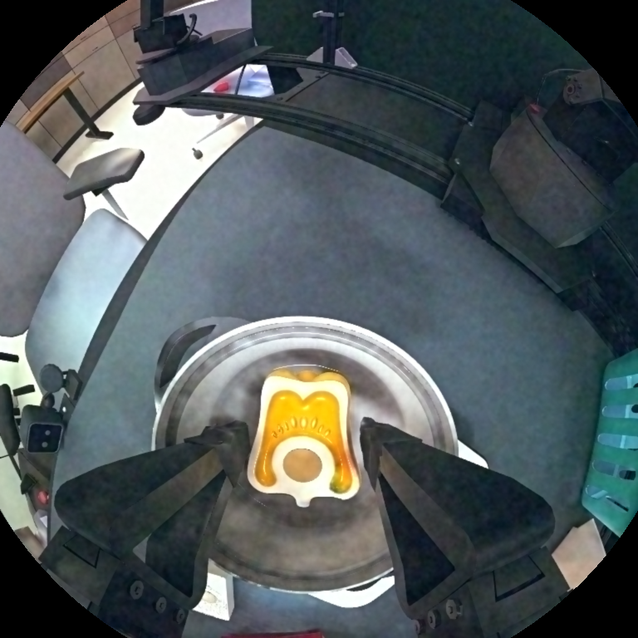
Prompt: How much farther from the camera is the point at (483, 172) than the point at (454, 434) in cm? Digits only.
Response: 9.9

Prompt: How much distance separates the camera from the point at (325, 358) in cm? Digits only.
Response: 13.4

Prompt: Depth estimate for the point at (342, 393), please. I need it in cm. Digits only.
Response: 9.6

